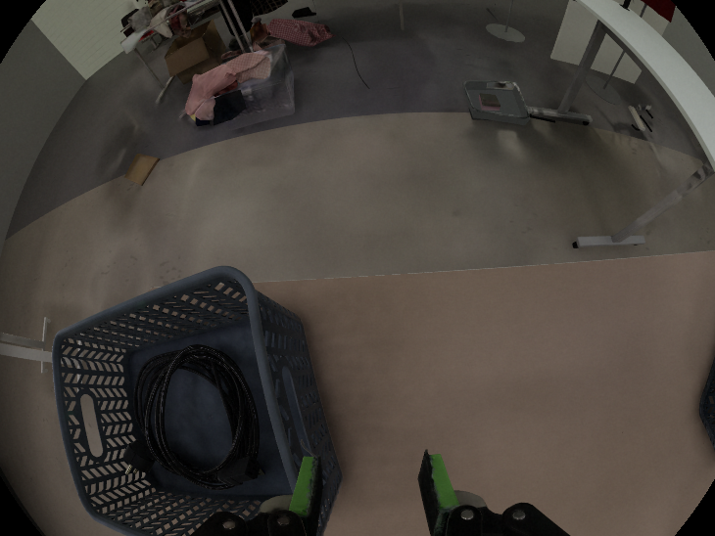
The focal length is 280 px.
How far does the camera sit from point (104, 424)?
0.22m

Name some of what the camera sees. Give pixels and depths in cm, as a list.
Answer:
- grey box [516,106]: 141.3 cm
- black power cable [234,477]: 20.0 cm
- blue-grey plastic basket [269,373]: 15.2 cm

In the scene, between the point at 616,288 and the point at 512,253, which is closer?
the point at 616,288

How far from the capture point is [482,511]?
0.232ft

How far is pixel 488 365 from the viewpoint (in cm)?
25.0

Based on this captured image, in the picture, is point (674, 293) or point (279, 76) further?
point (279, 76)

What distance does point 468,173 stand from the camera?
131.6 cm

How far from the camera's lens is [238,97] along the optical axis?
1.33 meters

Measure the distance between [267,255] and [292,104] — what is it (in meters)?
0.98

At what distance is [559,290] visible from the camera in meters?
0.26

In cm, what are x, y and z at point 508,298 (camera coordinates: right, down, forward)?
(15.7, 3.2, 26.6)

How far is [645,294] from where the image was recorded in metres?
0.23

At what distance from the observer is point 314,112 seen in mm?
1592

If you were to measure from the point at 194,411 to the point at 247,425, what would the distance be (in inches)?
3.01

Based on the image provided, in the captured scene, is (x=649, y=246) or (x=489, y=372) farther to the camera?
(x=649, y=246)

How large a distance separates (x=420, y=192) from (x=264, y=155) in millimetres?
934

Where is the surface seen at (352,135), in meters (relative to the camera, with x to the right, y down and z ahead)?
(-0.031, -0.748, 1.487)

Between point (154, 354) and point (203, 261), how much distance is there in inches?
48.48
